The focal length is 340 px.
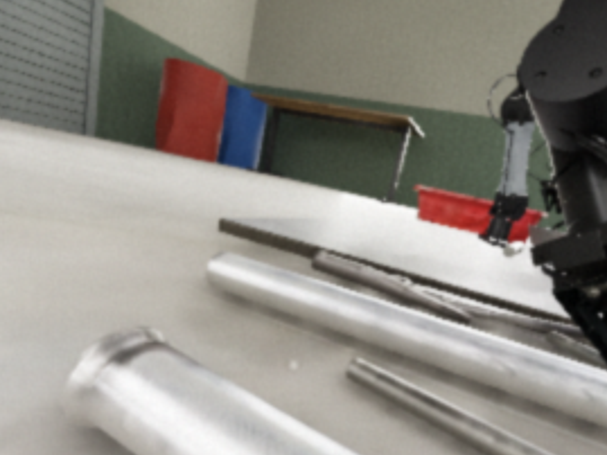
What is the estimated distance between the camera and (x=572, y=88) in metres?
0.155

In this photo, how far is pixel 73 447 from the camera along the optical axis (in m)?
0.102

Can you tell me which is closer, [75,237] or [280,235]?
[75,237]

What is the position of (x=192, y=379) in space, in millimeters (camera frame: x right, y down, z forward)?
(-27, 41, 93)

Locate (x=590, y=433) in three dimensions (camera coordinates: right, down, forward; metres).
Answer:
(0.134, 0.096, 0.126)

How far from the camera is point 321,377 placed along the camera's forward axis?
14.8cm

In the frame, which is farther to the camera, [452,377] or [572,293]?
[572,293]

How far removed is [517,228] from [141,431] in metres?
1.356

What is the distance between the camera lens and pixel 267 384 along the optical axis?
0.139 m

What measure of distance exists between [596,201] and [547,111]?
7.1cm

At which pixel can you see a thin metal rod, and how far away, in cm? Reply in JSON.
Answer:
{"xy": [499, 447], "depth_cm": 10.1}

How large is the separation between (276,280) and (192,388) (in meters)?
0.119

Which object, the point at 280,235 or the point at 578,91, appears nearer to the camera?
the point at 578,91

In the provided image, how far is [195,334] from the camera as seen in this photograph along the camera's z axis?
0.173 metres

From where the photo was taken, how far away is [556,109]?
16.4cm

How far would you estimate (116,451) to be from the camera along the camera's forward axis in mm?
101

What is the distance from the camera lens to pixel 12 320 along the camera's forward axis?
165 millimetres

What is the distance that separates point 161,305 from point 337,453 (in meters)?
0.153
